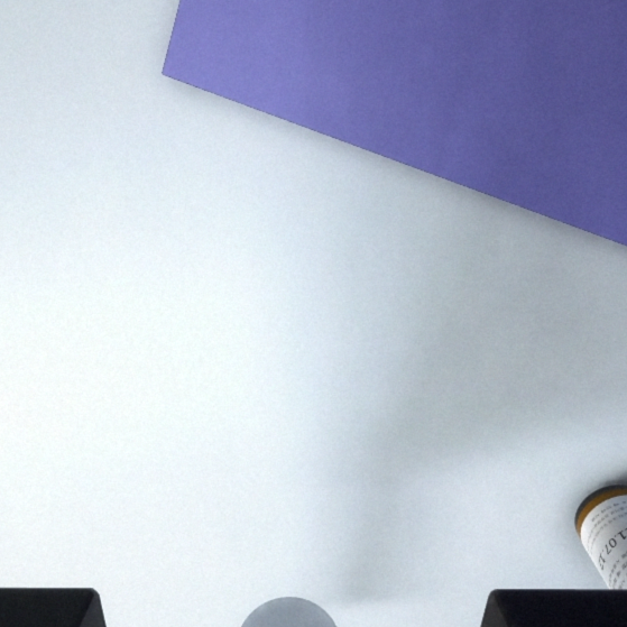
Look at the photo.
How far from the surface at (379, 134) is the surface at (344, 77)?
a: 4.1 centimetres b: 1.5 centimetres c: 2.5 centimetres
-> b
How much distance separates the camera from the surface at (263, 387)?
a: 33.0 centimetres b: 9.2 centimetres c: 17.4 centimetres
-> c
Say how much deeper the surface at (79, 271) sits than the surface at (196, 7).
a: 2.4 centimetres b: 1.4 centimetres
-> a
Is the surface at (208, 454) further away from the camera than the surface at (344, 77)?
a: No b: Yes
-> b
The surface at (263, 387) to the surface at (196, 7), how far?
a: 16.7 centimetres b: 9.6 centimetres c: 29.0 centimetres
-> b
